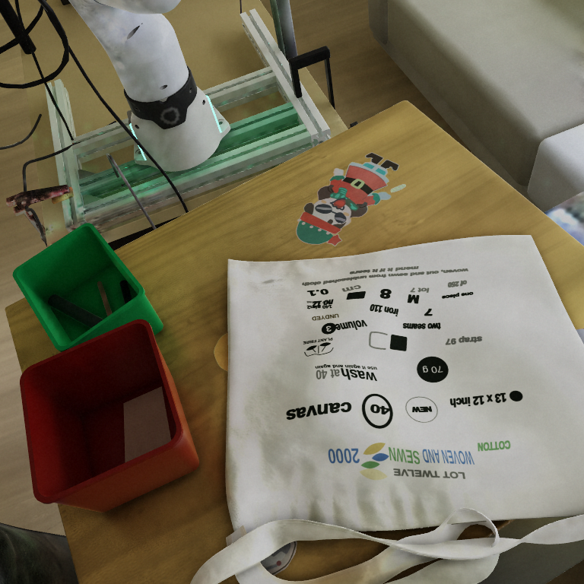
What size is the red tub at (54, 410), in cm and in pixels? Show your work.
Real size: about 15.1 cm
Opposite edges: (66, 349), (130, 500)
Apparent size = sqrt((130 - 66)^2 + (500 - 349)^2) = 164 px
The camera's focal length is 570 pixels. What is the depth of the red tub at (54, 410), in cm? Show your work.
Depth = focal length * real size / apparent size = 570 * 15.1 / 164 = 52.5 cm
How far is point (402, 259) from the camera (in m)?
0.630
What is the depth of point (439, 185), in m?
0.691
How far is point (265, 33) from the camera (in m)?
1.245
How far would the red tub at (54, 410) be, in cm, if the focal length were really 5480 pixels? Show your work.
Depth = focal length * real size / apparent size = 5480 * 15.1 / 164 = 504.6 cm
